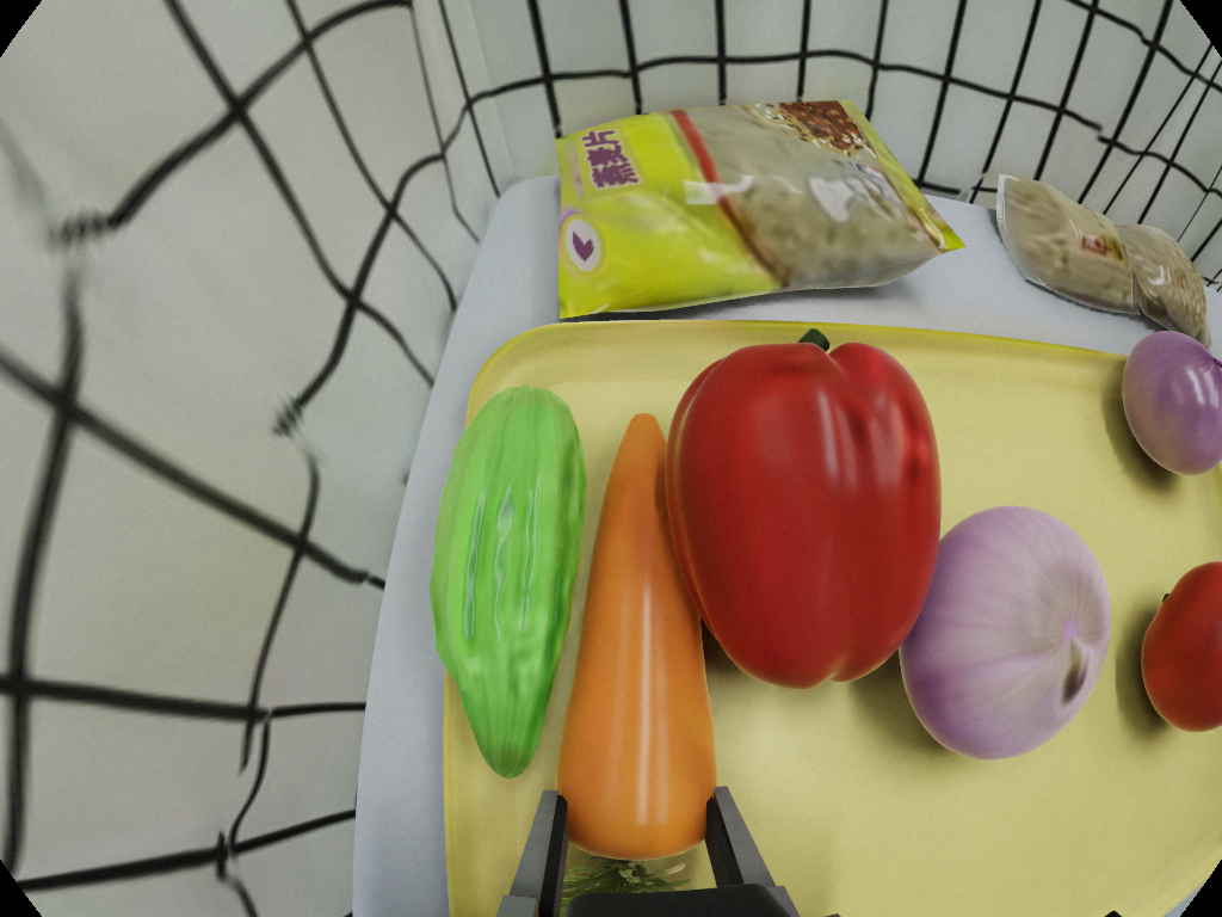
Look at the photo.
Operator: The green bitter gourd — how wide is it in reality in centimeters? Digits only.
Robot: 4.2
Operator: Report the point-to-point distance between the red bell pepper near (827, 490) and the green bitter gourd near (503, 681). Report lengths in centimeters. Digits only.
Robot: 9.4
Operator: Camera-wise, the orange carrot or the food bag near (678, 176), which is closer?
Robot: orange carrot
